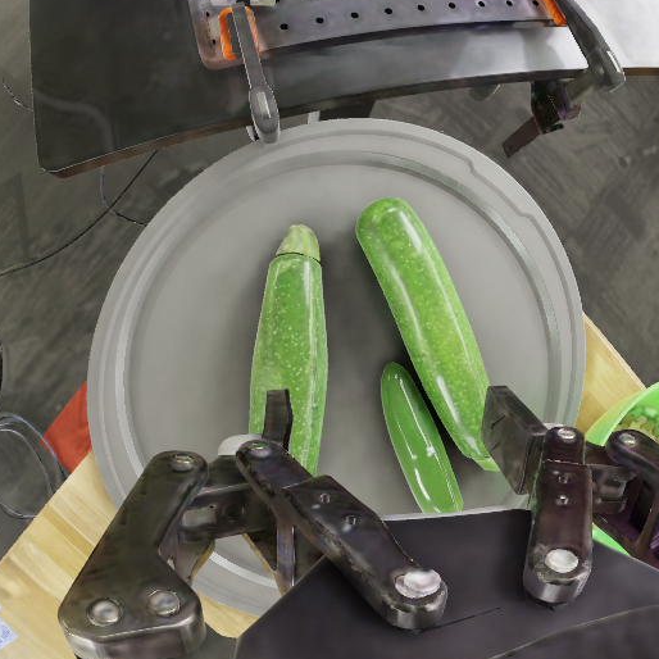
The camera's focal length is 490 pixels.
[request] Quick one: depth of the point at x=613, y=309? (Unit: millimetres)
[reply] 1138 millimetres
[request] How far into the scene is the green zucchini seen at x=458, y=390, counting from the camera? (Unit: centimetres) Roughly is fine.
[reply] 28 centimetres
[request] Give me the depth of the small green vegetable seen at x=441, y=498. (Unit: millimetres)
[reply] 293 millimetres
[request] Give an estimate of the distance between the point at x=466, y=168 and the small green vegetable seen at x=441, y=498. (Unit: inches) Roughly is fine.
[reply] 8 inches
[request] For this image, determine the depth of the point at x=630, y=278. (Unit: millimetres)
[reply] 1141 millimetres
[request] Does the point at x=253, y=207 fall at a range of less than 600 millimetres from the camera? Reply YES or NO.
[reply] YES
